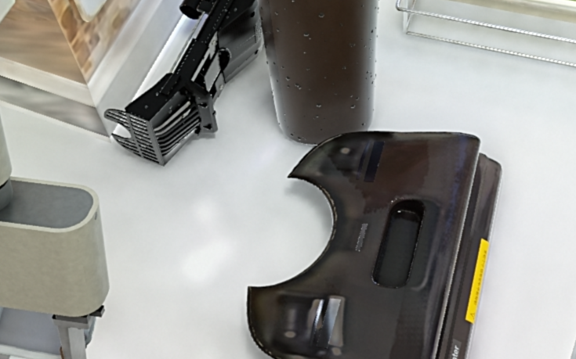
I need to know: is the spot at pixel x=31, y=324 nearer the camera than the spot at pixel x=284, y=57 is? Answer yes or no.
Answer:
yes
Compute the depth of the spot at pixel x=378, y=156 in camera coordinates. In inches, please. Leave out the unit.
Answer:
35.0
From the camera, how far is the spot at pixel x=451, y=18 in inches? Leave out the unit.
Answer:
36.5
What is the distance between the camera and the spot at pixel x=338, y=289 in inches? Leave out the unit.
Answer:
32.6
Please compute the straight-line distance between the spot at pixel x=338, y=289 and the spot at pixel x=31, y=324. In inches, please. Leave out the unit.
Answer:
10.2
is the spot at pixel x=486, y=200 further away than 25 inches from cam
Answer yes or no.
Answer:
yes
